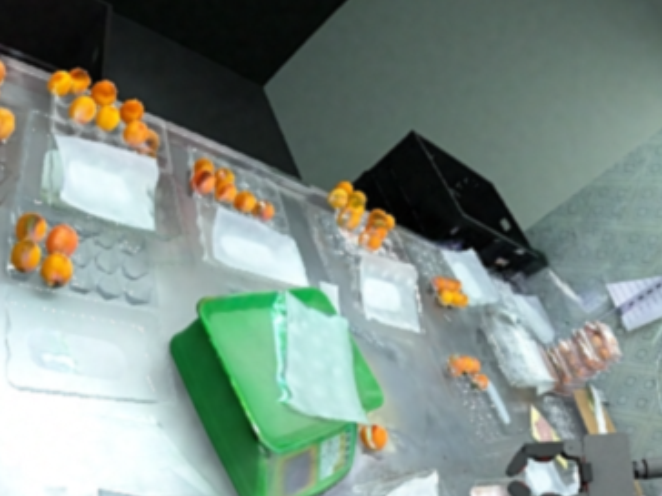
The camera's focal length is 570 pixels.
Along the viewing direction, how far away is the spot at pixel (239, 357)? Report lengths in cm. No need to be exact. Answer in a sentence.
The spot at pixel (239, 357) has a depth from the camera of 73 cm.
What's farther from the viewpoint: the spot at pixel (19, 235) or the pale rectangular sheet near (313, 351)? Answer in a sentence.
Of the spot at pixel (19, 235) and the pale rectangular sheet near (313, 351), the one with the larger depth is the pale rectangular sheet near (313, 351).
Give me the range from the camera to the spot at pixel (548, 446). Report lengths in cm. No need to be exact. Answer in a sentence.
The camera is separated from the spot at pixel (548, 446) by 112 cm.
Identify the one closer to the camera: the spot at pixel (255, 269) or the spot at pixel (230, 404). Answer in a sentence.
Checking the spot at pixel (255, 269) against the spot at pixel (230, 404), the one with less depth is the spot at pixel (230, 404).
Tell me the distance from the camera to the spot at pixel (590, 464). Report lengths in cm. No need to be exact. Answer in a sentence.
From where the picture was taken, the spot at pixel (590, 464) is about 106 cm away.
please estimate depth for the spot at pixel (264, 273)
Report lengths in cm. No need to be exact. Answer in a sentence.
The spot at pixel (264, 273) sits 105 cm from the camera.
